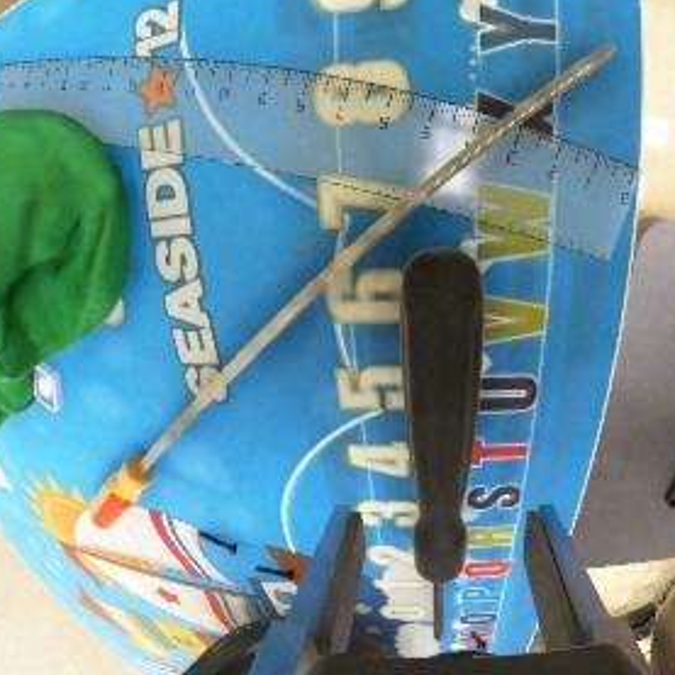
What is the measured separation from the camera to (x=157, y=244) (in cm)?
11.6

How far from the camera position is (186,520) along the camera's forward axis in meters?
0.173

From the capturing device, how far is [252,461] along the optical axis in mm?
145

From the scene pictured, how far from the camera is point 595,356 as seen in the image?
10.3 centimetres

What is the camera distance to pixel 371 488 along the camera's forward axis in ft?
0.459

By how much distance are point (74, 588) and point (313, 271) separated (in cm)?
34.7

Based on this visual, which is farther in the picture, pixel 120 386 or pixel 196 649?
pixel 196 649

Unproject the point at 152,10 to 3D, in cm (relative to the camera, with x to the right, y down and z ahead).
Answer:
(-5.6, -8.5, 8.7)

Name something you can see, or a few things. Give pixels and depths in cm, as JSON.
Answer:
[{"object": "clear plastic ruler", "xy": [179, 98], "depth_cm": 9.5}, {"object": "black handled screwdriver", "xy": [442, 349], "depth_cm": 9.0}, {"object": "long red yellow screwdriver", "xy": [110, 503], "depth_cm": 15.4}, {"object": "green cloth", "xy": [23, 279], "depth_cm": 10.8}]

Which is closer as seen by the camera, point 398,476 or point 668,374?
point 398,476

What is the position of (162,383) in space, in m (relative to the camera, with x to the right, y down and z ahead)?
(-0.060, 0.016, 0.139)

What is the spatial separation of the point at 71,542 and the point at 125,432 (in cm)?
14.5

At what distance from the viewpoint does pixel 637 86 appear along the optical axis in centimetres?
7.1

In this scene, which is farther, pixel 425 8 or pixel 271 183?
pixel 271 183

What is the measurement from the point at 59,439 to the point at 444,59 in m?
0.209

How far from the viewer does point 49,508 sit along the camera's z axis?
208 mm

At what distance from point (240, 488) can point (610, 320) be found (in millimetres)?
137

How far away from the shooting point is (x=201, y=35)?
88mm
